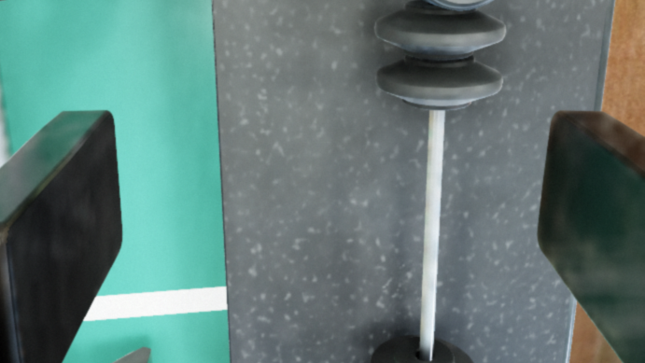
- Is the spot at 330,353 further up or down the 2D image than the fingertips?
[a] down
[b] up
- a
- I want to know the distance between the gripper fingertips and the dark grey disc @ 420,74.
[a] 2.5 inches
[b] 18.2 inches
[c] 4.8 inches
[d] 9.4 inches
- a
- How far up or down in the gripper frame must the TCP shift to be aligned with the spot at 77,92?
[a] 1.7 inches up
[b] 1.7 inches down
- b
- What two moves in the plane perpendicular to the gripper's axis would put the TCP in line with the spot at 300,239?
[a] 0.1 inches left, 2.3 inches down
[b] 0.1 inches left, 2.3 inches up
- a
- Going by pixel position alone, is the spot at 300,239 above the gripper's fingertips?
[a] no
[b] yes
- a
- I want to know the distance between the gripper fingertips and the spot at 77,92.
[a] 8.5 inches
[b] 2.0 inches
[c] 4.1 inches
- a
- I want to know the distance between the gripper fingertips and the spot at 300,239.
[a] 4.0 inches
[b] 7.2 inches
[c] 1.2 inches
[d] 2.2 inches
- a
